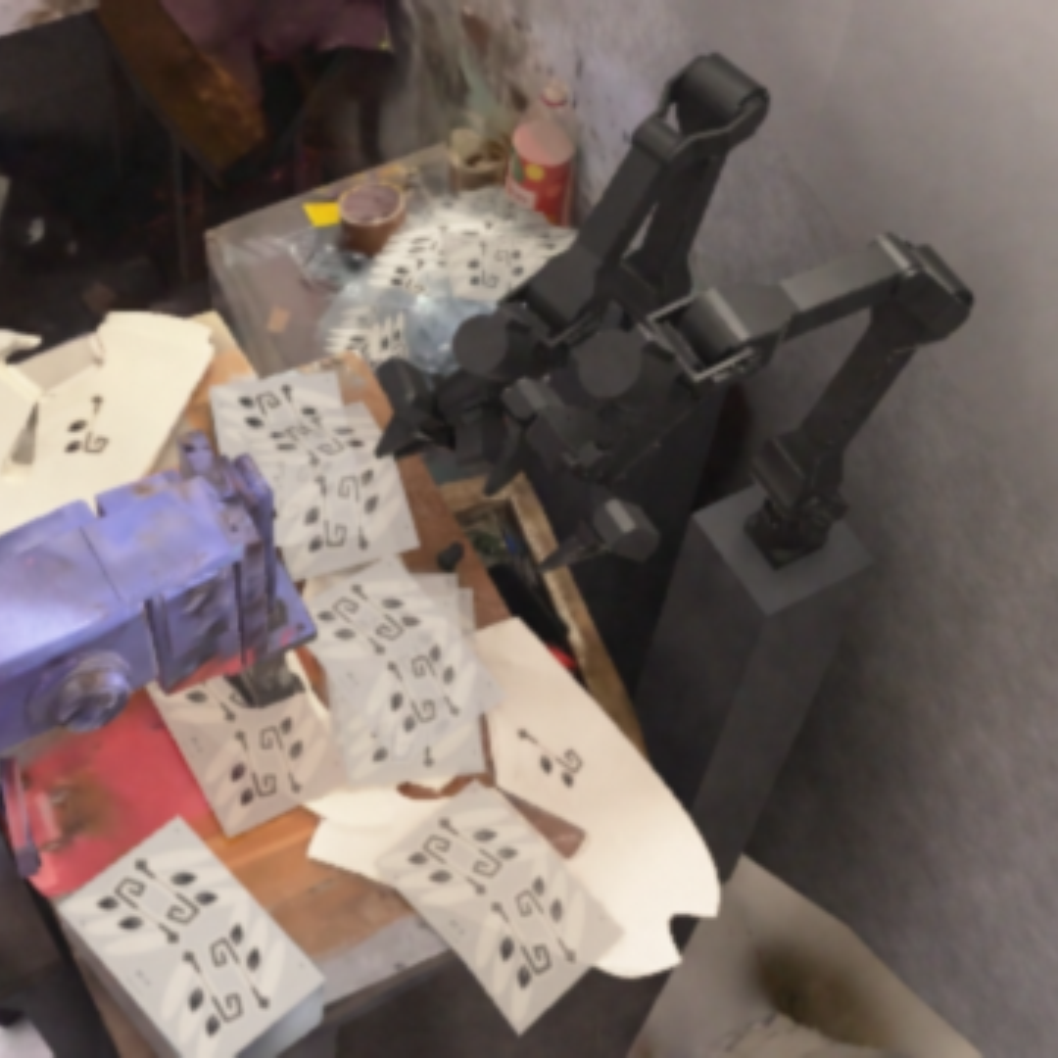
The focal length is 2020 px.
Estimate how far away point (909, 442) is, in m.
2.114
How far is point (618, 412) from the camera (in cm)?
169.7
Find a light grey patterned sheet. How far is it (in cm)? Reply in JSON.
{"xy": [307, 477], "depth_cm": 204.3}
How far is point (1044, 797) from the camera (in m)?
2.102
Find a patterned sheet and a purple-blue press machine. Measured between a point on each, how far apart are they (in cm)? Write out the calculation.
Patterned sheet: pixel (245, 789), depth: about 195.9 cm
Purple-blue press machine: pixel (30, 621), depth: about 164.6 cm
Difference in the image plane: about 22.1 cm
Depth difference = 195.9 - 164.6 = 31.3 cm
Distance = sqrt(difference in the image plane^2 + depth difference^2) = sqrt(22.1^2 + 31.3^2) = 38.3 cm
